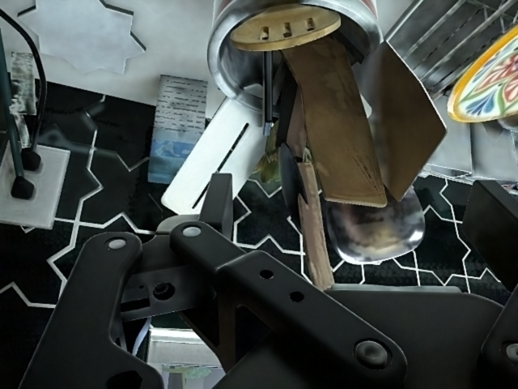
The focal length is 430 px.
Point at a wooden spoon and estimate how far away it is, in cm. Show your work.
Pixel: (252, 40)
Endpoints: (230, 37), (339, 15)
Span in the image = √((339 - 230)² + (37 - 15)²) = 111 px
True span ≈ 6.2 cm
Depth = focal length × true span / span in the image = 430 × 6.2 / 111 = 24.0 cm
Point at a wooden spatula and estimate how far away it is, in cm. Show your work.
Pixel: (342, 122)
Endpoints: (305, 136), (366, 117)
Span in the image = √((366 - 305)² + (136 - 117)²) = 64 px
True span ≈ 5.0 cm
Depth = focal length × true span / span in the image = 430 × 5.0 / 64 = 33.6 cm
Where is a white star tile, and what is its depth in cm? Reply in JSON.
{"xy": [87, 40], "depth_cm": 54.3}
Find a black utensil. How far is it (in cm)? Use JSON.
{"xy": [289, 183], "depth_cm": 38.7}
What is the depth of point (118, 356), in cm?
7.6
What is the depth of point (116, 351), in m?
0.08
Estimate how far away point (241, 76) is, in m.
0.40
